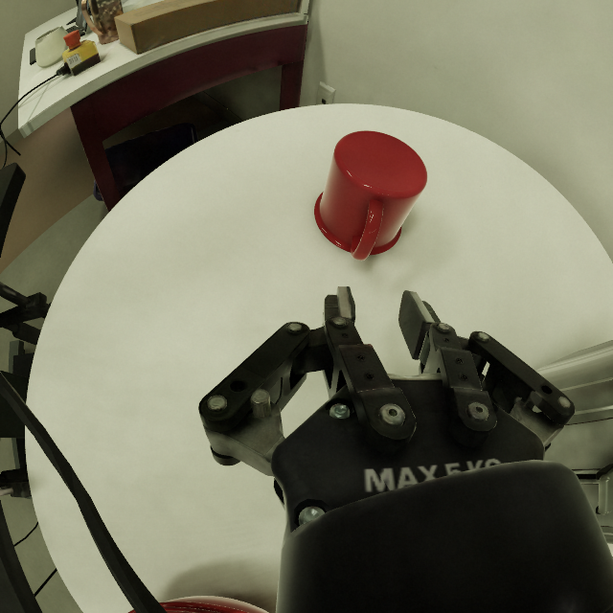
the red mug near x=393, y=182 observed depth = 0.207 m
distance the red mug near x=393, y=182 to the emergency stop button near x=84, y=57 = 0.732 m
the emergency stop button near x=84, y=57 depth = 0.363 m
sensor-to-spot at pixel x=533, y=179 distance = 0.374 m
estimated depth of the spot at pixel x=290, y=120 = 0.338 m
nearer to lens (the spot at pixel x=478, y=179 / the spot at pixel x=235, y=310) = The spot at pixel x=235, y=310
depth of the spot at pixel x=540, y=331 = 0.273 m
